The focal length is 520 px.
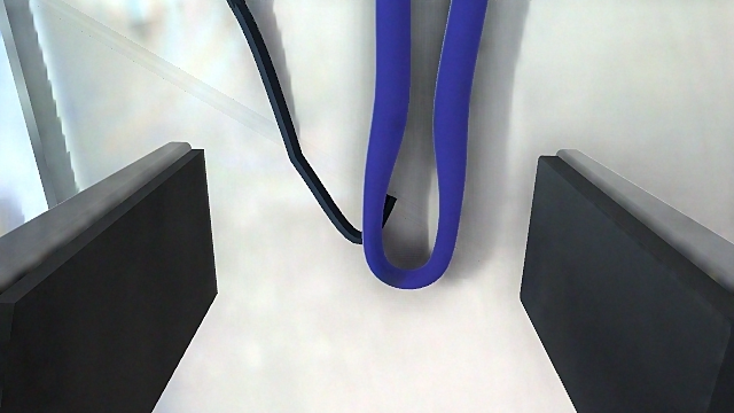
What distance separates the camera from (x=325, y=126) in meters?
0.130

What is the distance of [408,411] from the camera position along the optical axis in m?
0.136

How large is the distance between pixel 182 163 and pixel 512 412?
0.104 m

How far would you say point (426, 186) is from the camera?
5.11 inches

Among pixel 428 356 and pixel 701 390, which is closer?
pixel 701 390

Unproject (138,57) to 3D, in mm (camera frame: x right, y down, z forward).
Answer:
(-57, -37, 130)

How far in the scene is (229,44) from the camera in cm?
12.9

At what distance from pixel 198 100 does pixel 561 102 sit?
8.9cm

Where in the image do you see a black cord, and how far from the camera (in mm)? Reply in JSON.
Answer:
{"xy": [286, 130], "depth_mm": 128}

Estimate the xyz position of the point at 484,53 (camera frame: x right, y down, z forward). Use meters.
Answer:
(0.028, -0.037, 0.126)

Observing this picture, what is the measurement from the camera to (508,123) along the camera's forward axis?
12.7 centimetres

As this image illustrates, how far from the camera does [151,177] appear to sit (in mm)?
74

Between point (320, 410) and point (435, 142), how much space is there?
75 millimetres

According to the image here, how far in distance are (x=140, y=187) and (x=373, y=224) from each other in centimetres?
6.3

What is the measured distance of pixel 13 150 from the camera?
5.10 inches

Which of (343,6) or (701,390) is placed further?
(343,6)

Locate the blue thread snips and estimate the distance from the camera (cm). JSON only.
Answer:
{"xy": [387, 71], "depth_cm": 12.0}

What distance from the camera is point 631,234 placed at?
0.188 ft

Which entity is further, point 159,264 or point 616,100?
point 616,100
